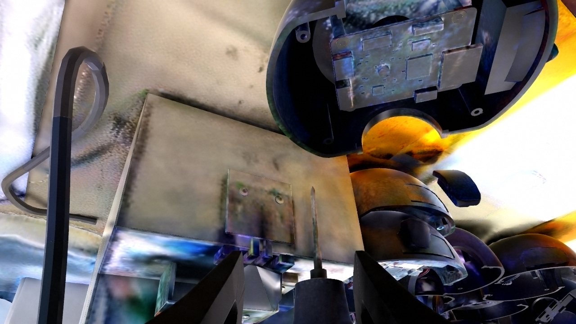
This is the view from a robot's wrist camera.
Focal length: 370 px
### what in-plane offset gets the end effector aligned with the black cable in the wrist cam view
2.7 inches to the left, then 1.8 inches up

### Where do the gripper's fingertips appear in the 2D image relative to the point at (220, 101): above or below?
below

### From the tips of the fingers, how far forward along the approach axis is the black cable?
0.6 inches

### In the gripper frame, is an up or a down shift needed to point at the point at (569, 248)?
down

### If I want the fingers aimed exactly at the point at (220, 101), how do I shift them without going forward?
1.7 inches to the left, then 0.8 inches up

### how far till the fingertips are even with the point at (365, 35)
2.2 inches

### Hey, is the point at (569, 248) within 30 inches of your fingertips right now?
yes

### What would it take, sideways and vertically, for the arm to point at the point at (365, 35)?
1.0 inches to the right, then 2.4 inches up

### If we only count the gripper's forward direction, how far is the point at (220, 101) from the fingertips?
4.2 inches

